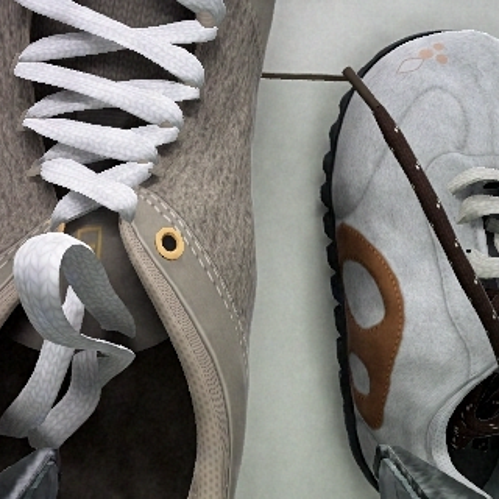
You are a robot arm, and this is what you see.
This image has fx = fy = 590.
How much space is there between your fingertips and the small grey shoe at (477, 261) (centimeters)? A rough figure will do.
11 cm.

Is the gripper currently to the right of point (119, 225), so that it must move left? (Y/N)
Y.

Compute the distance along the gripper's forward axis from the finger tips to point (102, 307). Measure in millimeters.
30 mm.

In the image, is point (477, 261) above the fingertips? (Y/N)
Y.

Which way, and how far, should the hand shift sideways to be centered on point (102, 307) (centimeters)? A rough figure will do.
2 cm left.

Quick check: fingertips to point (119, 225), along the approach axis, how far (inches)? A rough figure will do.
2 in.

